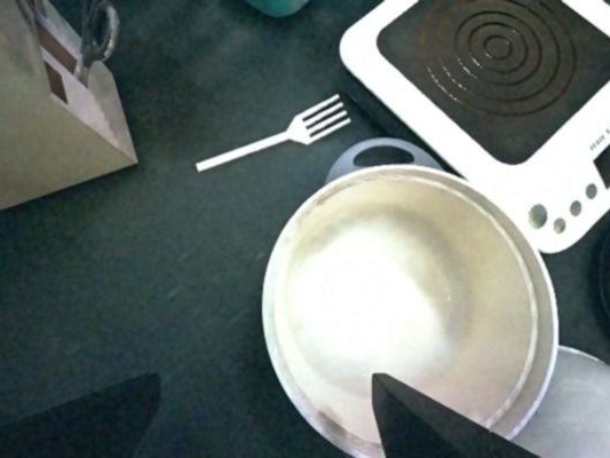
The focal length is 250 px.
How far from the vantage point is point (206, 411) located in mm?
146

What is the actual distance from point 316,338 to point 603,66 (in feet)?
0.760

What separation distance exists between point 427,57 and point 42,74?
0.190 metres

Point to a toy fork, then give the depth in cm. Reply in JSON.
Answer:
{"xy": [294, 132], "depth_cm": 17.6}

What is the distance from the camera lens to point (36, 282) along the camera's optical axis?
0.158 meters

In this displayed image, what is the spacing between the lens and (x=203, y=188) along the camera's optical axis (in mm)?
170

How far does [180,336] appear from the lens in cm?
15.3

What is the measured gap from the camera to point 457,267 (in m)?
0.152

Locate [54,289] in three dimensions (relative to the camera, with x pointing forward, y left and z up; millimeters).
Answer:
(158, 155, -37)

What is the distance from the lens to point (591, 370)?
119 mm

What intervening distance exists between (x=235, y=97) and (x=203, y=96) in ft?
0.076

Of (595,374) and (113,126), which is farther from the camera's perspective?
(113,126)

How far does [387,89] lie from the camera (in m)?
0.146

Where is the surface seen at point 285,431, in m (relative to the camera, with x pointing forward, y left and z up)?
(0.144, 0.011, -0.114)

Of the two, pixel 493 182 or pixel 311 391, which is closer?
pixel 311 391

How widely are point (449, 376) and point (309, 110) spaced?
0.588 feet

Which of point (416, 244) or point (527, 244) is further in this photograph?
point (416, 244)

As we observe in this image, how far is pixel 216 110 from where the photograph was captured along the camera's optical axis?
181 mm
